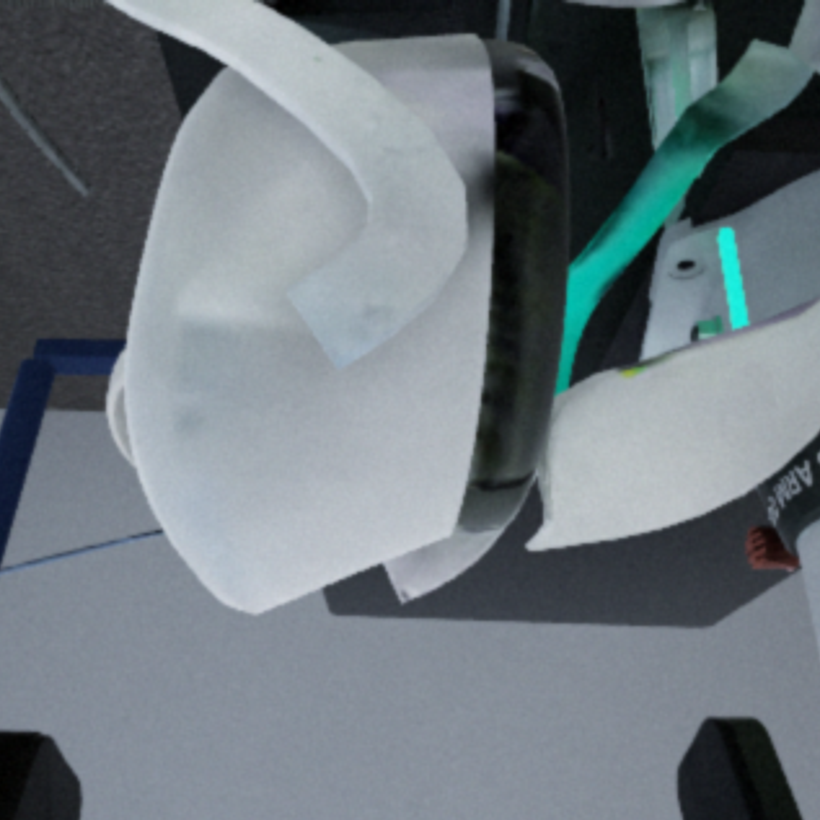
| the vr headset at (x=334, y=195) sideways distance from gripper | Left: 0.01m |
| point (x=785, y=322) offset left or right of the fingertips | Right: 0.11m |
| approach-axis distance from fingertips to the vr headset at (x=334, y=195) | 0.09m |
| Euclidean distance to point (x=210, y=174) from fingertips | 0.11m |
